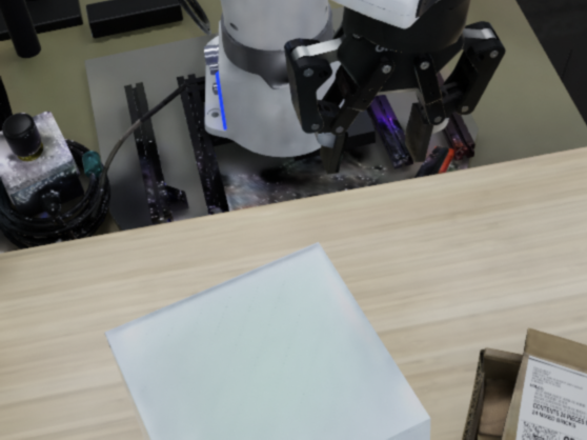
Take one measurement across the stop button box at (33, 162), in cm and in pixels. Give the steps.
Real size ≈ 11.5 cm
Edges: (12, 114), (57, 213)
Size in pixels = √((57 − 12)² + (213 − 114)²) = 109 px
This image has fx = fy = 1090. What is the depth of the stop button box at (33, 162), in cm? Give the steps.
Depth = focal length × real size ÷ size in pixels = 1090 × 11.5 ÷ 109 = 115.0 cm
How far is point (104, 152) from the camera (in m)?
1.27
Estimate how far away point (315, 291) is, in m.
0.76
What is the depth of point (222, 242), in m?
1.00
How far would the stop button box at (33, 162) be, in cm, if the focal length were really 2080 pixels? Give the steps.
Depth = focal length × real size ÷ size in pixels = 2080 × 11.5 ÷ 109 = 219.4 cm
